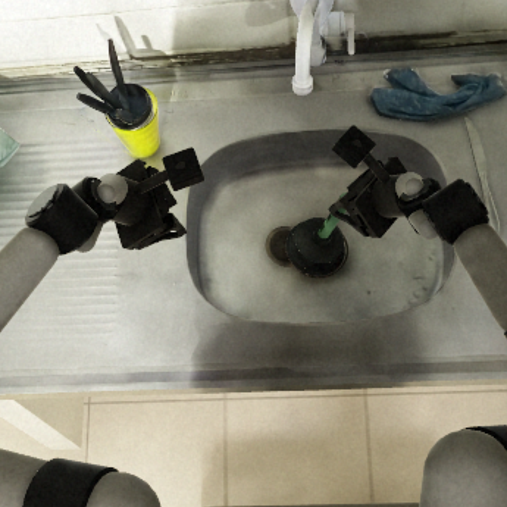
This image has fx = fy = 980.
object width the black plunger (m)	0.09
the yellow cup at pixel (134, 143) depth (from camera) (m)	1.47
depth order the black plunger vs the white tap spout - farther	black plunger
